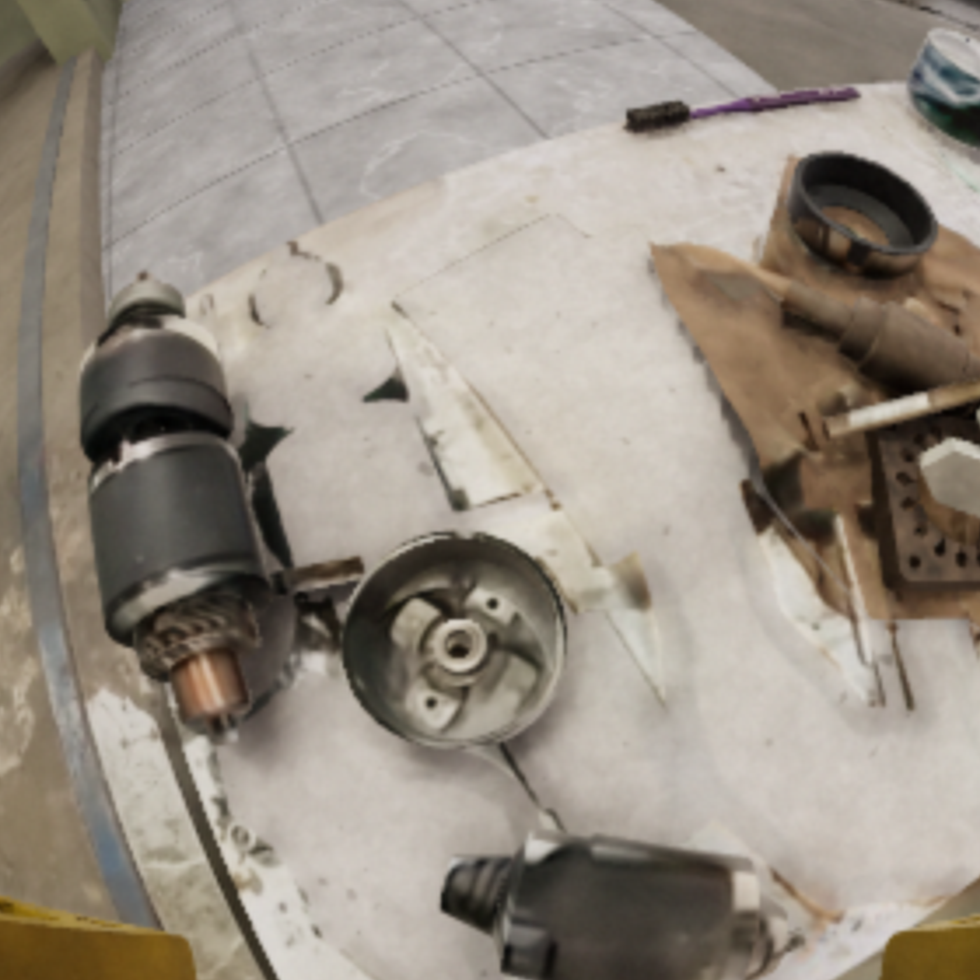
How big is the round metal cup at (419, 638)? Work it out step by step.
Actual size: about 7.1 cm
Edges: (340, 638), (566, 638)
Size in pixels = 566 - 340 = 226 px
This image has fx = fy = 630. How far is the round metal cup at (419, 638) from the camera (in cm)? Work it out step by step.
Distance = focal length * actual size / size in pixels = 630 * 7.1 / 226 = 19.8 cm
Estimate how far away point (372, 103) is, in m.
0.994
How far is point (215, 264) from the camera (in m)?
0.892
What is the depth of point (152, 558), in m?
0.165
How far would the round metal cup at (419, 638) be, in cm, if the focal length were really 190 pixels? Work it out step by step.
Distance = focal length * actual size / size in pixels = 190 * 7.1 / 226 = 6.0 cm
